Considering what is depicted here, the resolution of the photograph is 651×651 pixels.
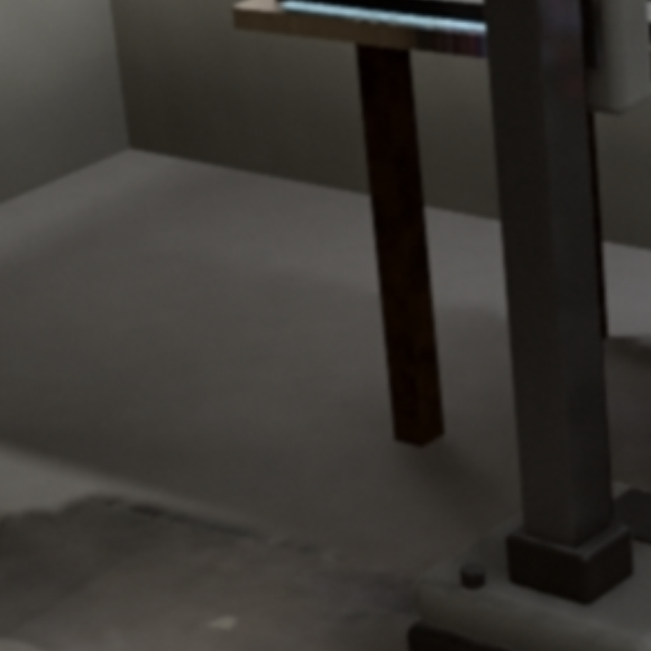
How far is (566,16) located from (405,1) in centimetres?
75.5

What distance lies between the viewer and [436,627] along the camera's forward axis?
441.9cm

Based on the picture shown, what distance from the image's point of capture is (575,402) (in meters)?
4.18

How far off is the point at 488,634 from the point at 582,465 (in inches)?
12.39

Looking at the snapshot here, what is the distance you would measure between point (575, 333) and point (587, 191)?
213 mm

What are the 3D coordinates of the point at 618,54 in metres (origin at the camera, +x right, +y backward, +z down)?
(0.424, -4.046, -0.392)

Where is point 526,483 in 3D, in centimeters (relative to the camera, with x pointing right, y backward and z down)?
(30.7, -426.9, 24.2)

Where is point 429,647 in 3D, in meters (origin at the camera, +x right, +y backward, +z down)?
(0.165, -4.408, 0.509)

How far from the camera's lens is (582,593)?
4.25 metres

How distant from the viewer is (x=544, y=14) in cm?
394.2

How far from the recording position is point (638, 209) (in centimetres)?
613.2

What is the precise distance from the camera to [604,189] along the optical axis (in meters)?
6.18

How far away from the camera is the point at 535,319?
4138mm

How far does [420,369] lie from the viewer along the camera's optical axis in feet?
17.27

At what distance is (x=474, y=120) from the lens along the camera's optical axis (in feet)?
20.86
